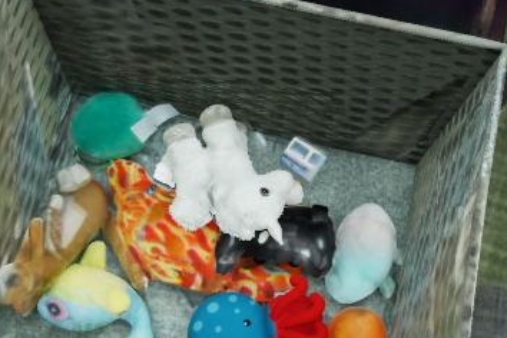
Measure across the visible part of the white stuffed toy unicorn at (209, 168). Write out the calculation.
Actual size ≈ 17.3 cm
Endpoints: (162, 160), (293, 183)
Size in the image = sqrt((293 - 162)^2 + (183 - 160)^2) = 133 px
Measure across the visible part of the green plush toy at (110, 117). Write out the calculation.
Actual size ≈ 9.8 cm
Endpoints: (91, 96), (139, 150)
Size in the image = sqrt((139 - 91)^2 + (150 - 96)^2) = 72 px
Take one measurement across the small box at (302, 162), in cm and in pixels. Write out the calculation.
Actual size ≈ 5.2 cm
Endpoints: (285, 150), (317, 172)
Size in the image = sqrt((317 - 285)^2 + (172 - 150)^2) = 39 px
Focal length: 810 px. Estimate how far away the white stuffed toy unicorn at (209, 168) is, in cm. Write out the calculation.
Distance = focal length * actual size / size in the image = 810 * 17.3 / 133 = 105.4 cm
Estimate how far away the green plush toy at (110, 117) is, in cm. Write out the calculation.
Distance = focal length * actual size / size in the image = 810 * 9.8 / 72 = 110.3 cm
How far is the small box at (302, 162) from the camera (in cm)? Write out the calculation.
Distance = focal length * actual size / size in the image = 810 * 5.2 / 39 = 108.0 cm
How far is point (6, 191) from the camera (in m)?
0.912
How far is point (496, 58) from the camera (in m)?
0.837
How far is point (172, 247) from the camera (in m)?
0.983
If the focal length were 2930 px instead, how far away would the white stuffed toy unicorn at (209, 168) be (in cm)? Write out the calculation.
Distance = focal length * actual size / size in the image = 2930 * 17.3 / 133 = 381.1 cm
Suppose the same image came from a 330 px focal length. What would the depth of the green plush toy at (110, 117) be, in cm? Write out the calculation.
Distance = focal length * actual size / size in the image = 330 * 9.8 / 72 = 44.9 cm
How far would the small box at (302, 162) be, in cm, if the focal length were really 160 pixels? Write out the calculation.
Distance = focal length * actual size / size in the image = 160 * 5.2 / 39 = 21.3 cm
